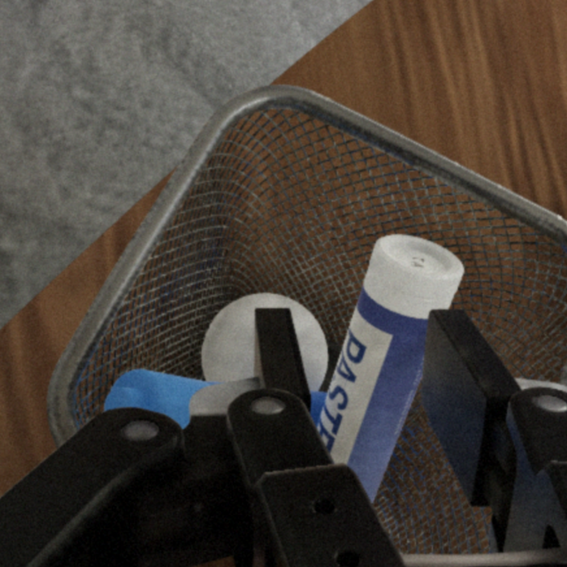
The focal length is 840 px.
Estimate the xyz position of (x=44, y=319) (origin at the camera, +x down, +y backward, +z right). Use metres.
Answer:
(0.012, -0.280, -0.081)

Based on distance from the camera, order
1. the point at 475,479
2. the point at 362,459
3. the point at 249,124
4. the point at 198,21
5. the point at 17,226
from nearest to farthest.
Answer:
the point at 475,479 < the point at 362,459 < the point at 249,124 < the point at 17,226 < the point at 198,21

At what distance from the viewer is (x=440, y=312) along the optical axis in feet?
0.54

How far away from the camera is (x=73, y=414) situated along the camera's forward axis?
0.16 metres

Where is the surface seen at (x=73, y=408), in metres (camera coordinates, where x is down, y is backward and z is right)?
(0.025, -0.163, -0.041)

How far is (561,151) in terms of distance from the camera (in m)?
0.33

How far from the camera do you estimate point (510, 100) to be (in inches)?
13.16

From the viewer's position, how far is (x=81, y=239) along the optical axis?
29.81 inches

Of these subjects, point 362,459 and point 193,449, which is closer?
point 193,449

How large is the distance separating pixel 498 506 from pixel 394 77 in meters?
0.23

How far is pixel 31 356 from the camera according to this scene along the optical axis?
275mm

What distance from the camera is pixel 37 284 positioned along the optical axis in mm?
736

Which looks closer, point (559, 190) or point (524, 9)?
point (559, 190)

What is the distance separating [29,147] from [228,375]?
0.59 meters

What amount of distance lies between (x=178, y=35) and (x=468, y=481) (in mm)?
771

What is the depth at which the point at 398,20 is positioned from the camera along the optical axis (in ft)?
1.11

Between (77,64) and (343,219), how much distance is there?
1.919 feet
